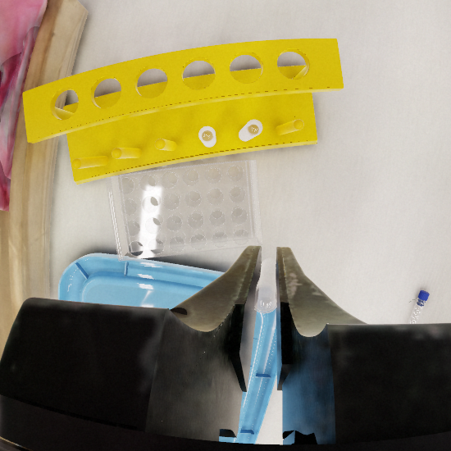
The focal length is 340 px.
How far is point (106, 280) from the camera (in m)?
0.299
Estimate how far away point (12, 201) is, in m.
0.225
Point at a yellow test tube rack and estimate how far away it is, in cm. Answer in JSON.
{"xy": [223, 103], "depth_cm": 27.7}
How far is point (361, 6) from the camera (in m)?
0.283
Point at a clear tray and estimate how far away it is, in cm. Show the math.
Position in the image: (123, 218)
Endpoints: (180, 166), (190, 253)
Size in pixels = sqrt((190 - 180)^2 + (253 - 166)^2) = 88 px
Physical size: about 7.5 cm
Distance = focal length * physical size / size in pixels = 340 * 7.5 / 88 = 29.0 cm
